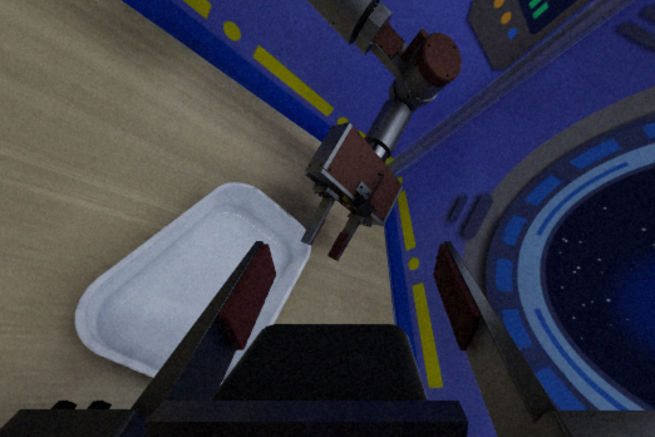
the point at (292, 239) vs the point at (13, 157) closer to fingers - the point at (292, 239)
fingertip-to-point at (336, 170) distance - 0.219 m
